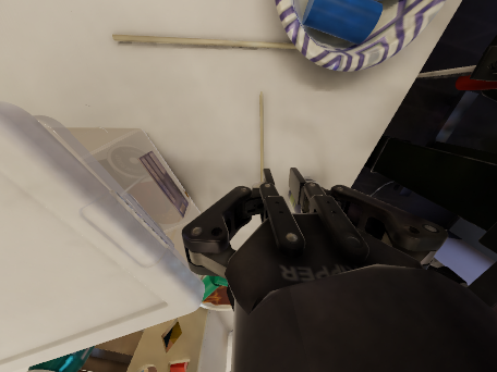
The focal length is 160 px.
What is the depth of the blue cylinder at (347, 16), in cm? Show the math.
Physical size ≈ 6.4 cm
Edge pixels: (308, 0), (374, 27)
Size in the image = √((374 - 308)² + (27 - 0)²) = 71 px
Depth = focal length × physical size / size in the image = 160 × 6.4 / 71 = 14.4 cm
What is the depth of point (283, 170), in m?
0.235
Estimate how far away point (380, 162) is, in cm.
33.0
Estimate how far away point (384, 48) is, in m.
0.146
